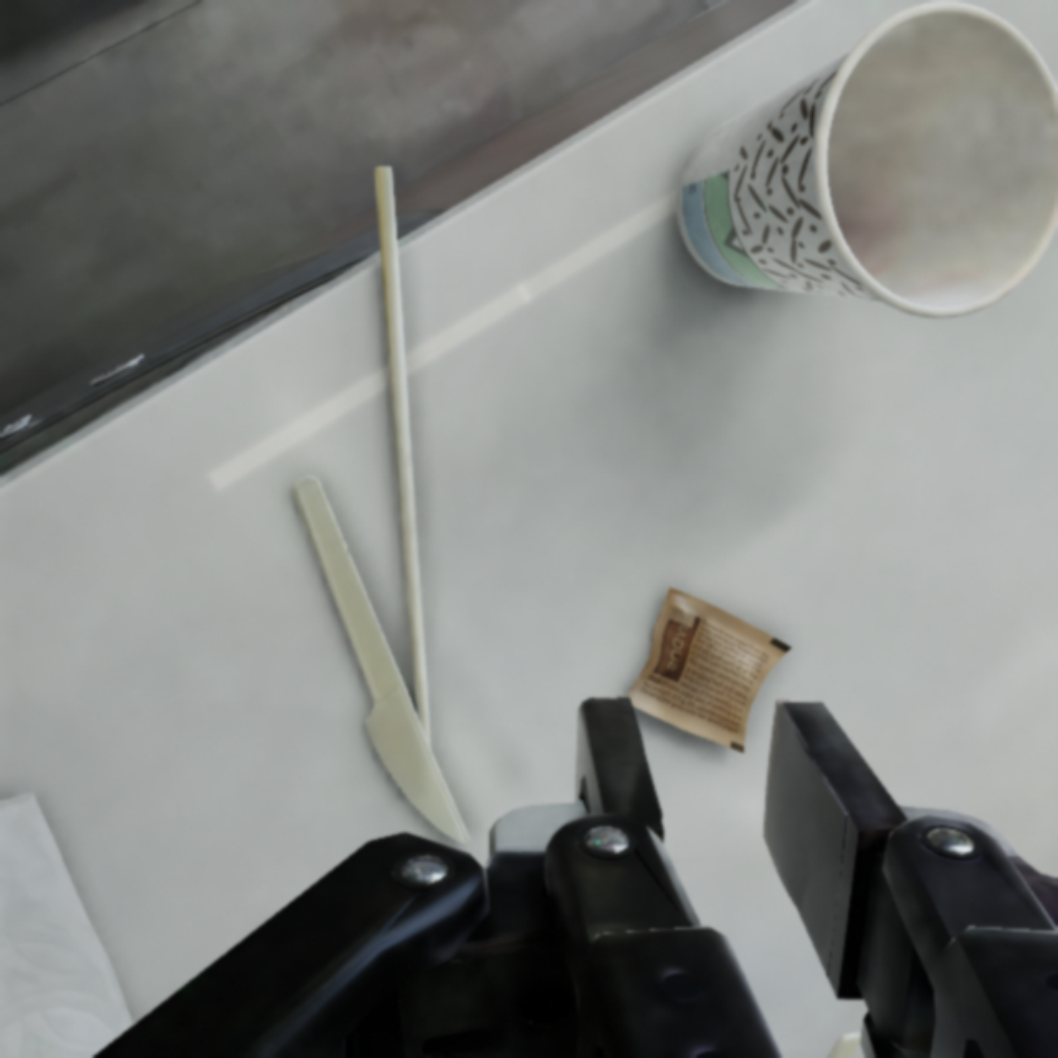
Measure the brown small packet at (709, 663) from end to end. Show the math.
Actual size: about 4.9 cm
Edge pixels: (680, 728), (731, 615)
Size in the image = sqrt((731 - 680)^2 + (728 - 615)^2) = 124 px
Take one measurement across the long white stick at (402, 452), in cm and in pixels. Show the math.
Actual size: about 19.6 cm
Edge pixels: (382, 167), (423, 732)
Size in the image = sqrt((423 - 382)^2 + (732 - 167)^2) = 566 px
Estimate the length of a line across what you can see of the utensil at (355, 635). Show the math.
Actual size: about 13.6 cm
Edge pixels: (292, 484), (437, 828)
Size in the image = sqrt((437 - 292)^2 + (828 - 484)^2) = 373 px
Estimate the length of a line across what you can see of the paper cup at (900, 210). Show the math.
Actual size: about 8.5 cm
Edge pixels: (812, 72), (967, 314)
Size in the image = sqrt((967 - 812)^2 + (314 - 72)^2) = 287 px
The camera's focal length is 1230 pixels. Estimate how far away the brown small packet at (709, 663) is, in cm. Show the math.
Depth = focal length * actual size / size in the image = 1230 * 4.9 / 124 = 48.6 cm
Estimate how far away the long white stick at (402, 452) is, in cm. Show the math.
Depth = focal length * actual size / size in the image = 1230 * 19.6 / 566 = 42.6 cm
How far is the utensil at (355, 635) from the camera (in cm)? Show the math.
Depth = focal length * actual size / size in the image = 1230 * 13.6 / 373 = 44.8 cm
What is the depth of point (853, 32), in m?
0.467
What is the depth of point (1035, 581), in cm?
53.7
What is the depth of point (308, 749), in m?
0.432
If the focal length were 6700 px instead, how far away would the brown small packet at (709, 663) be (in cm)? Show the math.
Depth = focal length * actual size / size in the image = 6700 * 4.9 / 124 = 264.8 cm
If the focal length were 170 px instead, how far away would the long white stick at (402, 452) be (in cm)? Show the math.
Depth = focal length * actual size / size in the image = 170 * 19.6 / 566 = 5.9 cm
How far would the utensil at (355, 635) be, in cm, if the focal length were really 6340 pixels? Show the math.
Depth = focal length * actual size / size in the image = 6340 * 13.6 / 373 = 231.2 cm
